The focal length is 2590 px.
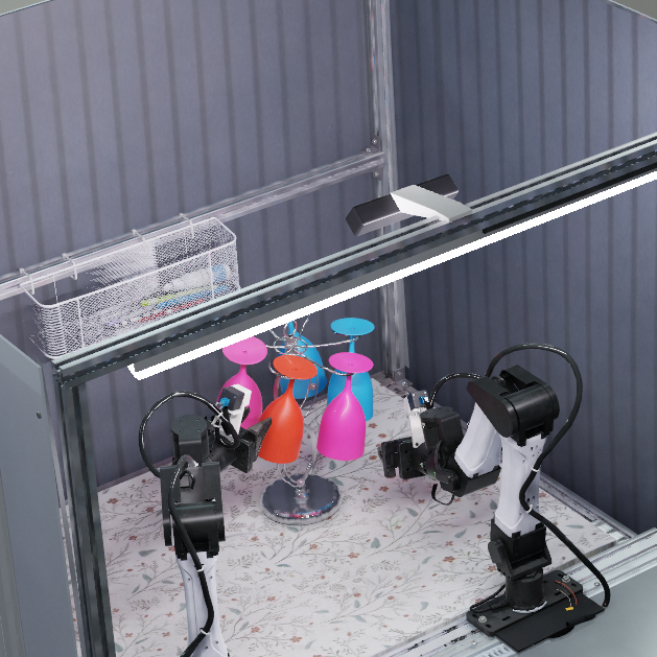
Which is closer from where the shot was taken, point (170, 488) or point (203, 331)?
point (203, 331)

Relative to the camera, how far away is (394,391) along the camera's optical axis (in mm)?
4931

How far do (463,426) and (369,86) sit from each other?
66.2 centimetres

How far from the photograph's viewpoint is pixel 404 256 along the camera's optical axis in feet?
11.304

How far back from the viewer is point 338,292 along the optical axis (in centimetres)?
344.0

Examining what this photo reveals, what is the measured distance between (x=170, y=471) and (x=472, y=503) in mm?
827

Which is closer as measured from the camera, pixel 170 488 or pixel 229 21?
pixel 170 488

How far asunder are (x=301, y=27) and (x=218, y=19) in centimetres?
18.3

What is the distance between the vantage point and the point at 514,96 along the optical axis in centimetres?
438.1

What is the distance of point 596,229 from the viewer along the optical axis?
4310 millimetres

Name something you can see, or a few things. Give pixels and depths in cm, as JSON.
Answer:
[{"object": "white mesh basket", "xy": [155, 283], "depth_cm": 453.4}, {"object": "metal wine glass rack", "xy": [302, 494], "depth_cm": 456.2}, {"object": "pink wine glass", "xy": [332, 430], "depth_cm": 439.2}, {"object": "orange wine glass", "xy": [278, 450], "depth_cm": 435.6}]

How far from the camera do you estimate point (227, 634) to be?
4259mm

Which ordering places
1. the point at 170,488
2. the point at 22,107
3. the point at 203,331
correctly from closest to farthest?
the point at 203,331 < the point at 170,488 < the point at 22,107

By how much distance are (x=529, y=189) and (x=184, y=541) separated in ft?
2.486

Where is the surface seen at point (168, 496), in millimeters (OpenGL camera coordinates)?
(-234, -247, -3804)

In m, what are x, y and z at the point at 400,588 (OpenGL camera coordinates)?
(0.120, -0.434, -4.343)

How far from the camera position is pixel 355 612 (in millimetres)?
4292

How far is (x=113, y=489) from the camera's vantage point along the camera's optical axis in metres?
4.656
